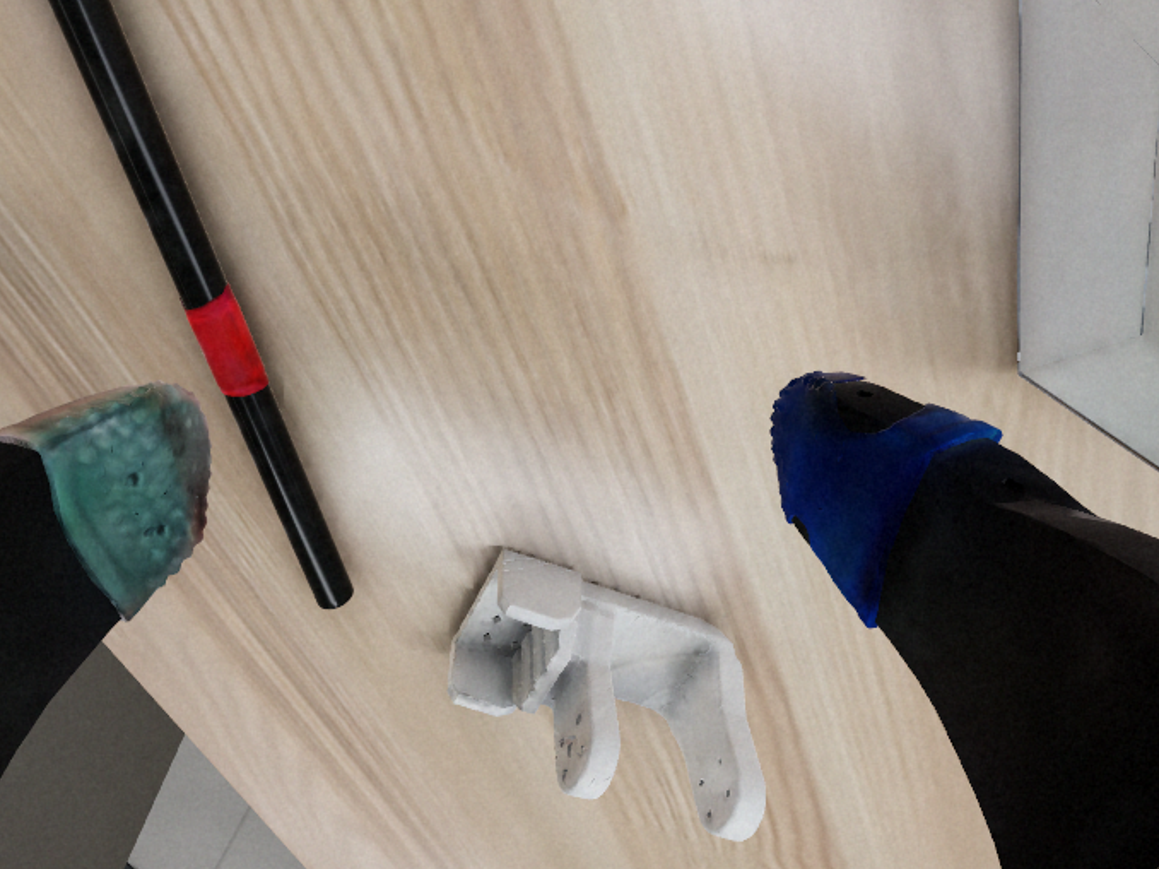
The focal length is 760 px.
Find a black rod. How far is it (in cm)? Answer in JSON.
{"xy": [122, 84], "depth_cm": 16.2}
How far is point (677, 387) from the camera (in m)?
0.213
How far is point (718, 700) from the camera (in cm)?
23.0
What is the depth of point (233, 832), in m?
1.404
